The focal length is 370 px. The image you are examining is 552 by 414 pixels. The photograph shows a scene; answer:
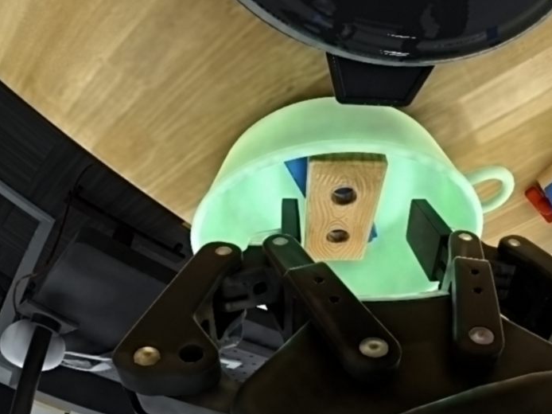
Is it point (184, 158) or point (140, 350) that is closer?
point (140, 350)

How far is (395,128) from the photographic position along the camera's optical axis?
0.490 ft

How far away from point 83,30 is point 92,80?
0.098 ft

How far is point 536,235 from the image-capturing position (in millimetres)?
265

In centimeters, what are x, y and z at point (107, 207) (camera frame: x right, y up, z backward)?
(-72.0, -1.1, -147.2)

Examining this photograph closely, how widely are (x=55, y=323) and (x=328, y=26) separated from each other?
528 mm

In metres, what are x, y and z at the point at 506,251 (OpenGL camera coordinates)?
(0.081, -0.017, -0.112)

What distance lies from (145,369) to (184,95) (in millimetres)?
146

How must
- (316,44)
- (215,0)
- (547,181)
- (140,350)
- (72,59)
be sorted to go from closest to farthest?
(140,350) → (316,44) → (215,0) → (72,59) → (547,181)

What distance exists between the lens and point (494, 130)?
0.614 ft

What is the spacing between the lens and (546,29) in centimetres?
13.6

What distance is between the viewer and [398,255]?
24.4cm

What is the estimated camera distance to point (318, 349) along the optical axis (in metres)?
0.08

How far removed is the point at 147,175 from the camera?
22.9 cm

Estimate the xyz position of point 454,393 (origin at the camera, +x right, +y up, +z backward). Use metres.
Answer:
(0.037, -0.040, -0.064)

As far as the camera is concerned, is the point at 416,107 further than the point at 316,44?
Yes

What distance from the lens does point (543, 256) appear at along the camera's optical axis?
0.340 ft

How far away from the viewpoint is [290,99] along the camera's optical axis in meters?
0.18

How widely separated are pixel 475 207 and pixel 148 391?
0.500 ft

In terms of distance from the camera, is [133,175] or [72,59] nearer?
[72,59]

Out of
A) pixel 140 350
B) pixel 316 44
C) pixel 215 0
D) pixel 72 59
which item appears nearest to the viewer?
pixel 140 350

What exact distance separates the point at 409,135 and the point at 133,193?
4.582 feet
